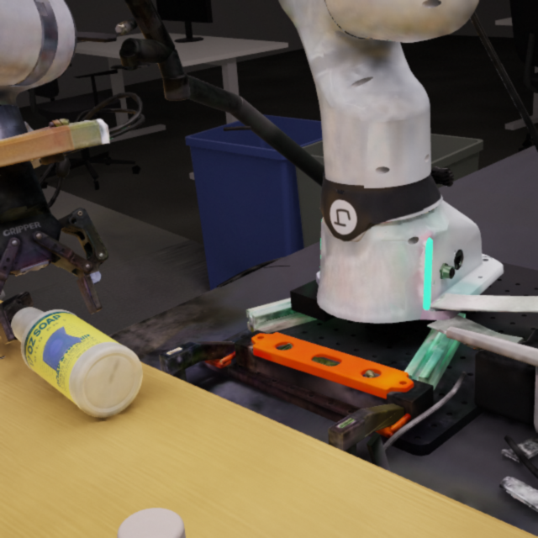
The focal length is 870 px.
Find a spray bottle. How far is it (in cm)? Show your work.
Location: (67, 355)
Edge pixels: (52, 385), (95, 328)
Size in pixels = sqrt((95 - 52)^2 + (385 - 328)^2) = 71 px
True size: about 6.5 cm
Depth = focal length * true size / size in pixels = 870 * 6.5 / 71 = 79.6 cm
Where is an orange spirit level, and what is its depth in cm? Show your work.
Location: (282, 360)
Edge pixels: (326, 395), (341, 352)
Size in pixels = sqrt((341 - 326)^2 + (395 - 352)^2) = 46 px
True size: about 4.7 cm
Depth = focal length * true size / size in pixels = 870 * 4.7 / 46 = 88.9 cm
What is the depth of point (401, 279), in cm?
88.4
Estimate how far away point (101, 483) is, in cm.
70.1
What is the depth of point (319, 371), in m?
0.85
